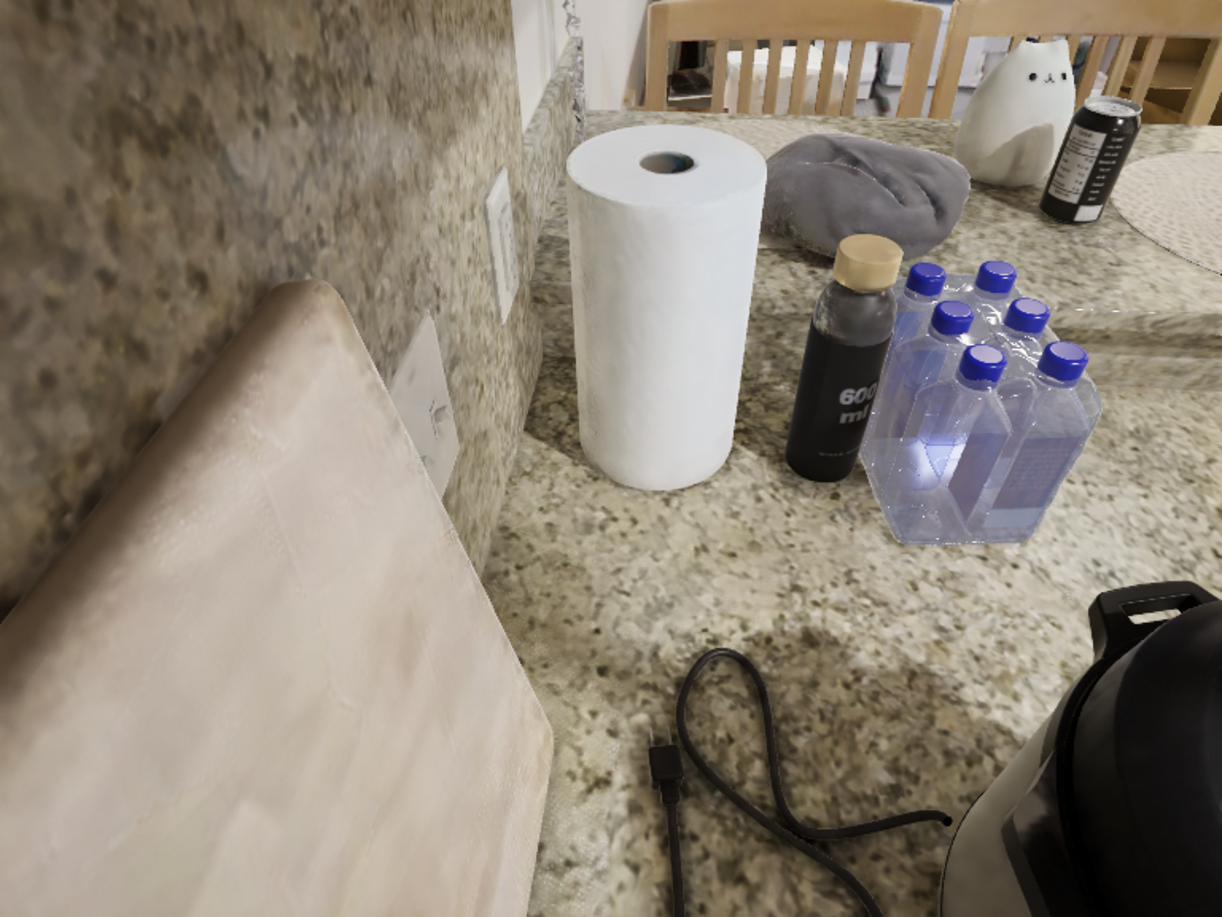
Q: How far should the jaws open to grab the drink can? (Unit: cm)
A: 6.7
Q: What would you say the width of the small bottle at (x=860, y=296) is? (Unit: cm)
A: 6.6
Q: Please report the distance between the lens and the chair at (x=898, y=21). (Unit: cm)
A: 124.6
Q: What's the paper towel roll's width? (Unit: cm)
A: 14.6
